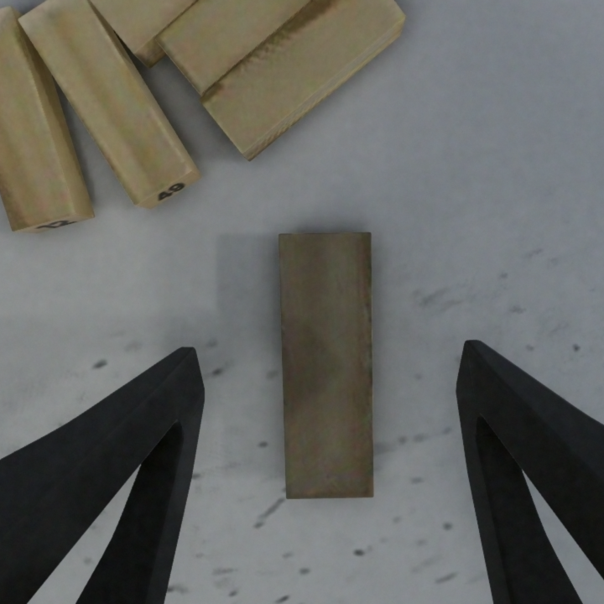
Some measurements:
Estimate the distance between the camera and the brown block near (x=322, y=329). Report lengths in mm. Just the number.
116
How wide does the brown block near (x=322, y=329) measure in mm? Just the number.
22
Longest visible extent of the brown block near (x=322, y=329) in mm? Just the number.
67
